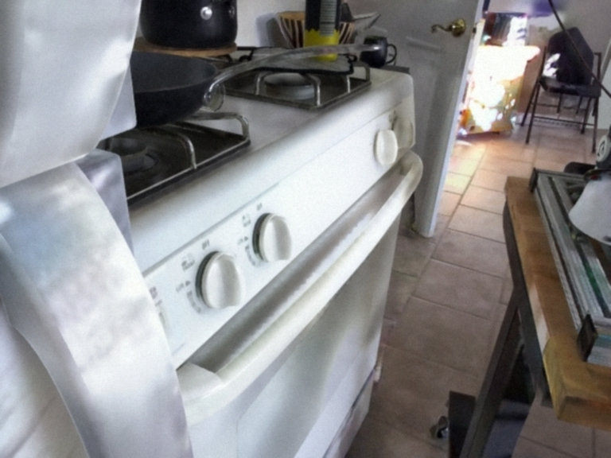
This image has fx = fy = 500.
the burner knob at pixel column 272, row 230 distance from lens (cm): 50.7
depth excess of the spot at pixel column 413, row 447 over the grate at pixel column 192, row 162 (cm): 81.3
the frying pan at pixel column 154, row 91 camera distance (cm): 44.5
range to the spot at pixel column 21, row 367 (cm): 19.8
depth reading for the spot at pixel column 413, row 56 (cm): 209.5
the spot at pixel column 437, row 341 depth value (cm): 167.3
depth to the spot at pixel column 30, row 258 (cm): 17.0
